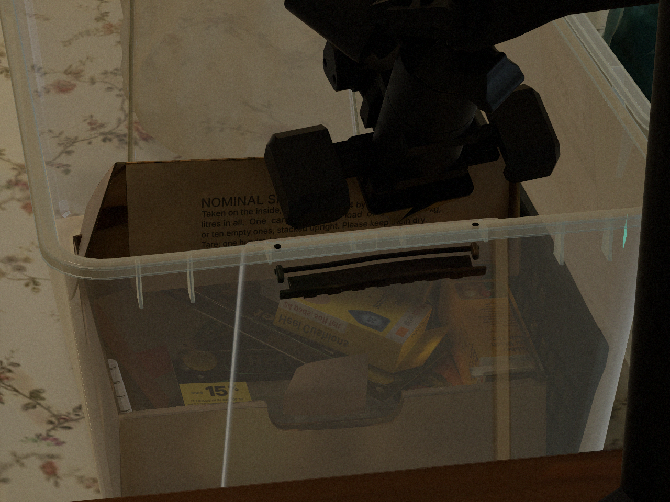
The spot at pixel column 543, row 129 is at a depth of 1.39 metres.
The spot at pixel column 525, row 458 lies at roughly 1.36 metres from the camera.
The depth of the spot at pixel column 10, row 445 is 1.50 metres.
Of the two, the spot at pixel column 493, row 5 and the spot at pixel column 180, row 234, the farther is the spot at pixel column 180, row 234.
Looking through the camera, the spot at pixel column 143, row 245 is about 1.43 metres away.
The range from the camera to the spot at pixel column 408, row 141 is 1.32 metres.
